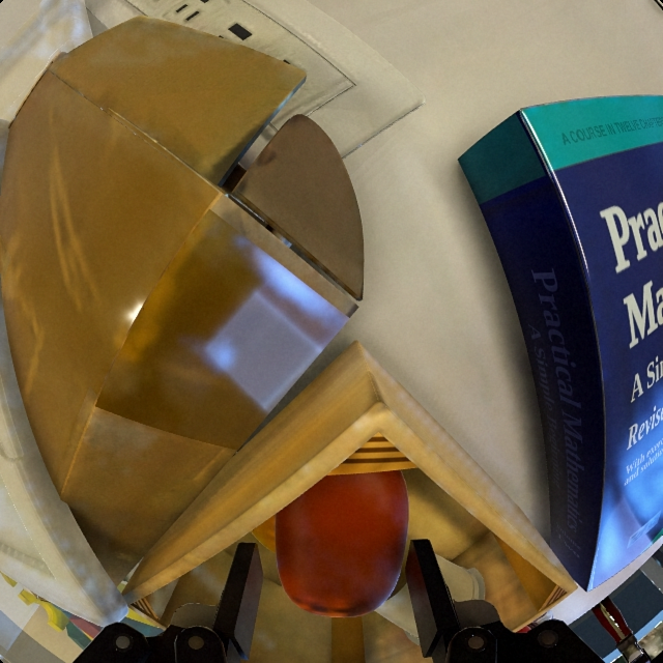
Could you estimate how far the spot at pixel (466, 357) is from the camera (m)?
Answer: around 0.121 m
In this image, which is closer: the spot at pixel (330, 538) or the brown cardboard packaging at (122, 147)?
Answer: the brown cardboard packaging at (122, 147)
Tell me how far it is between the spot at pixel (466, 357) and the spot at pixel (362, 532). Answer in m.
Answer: around 0.077 m
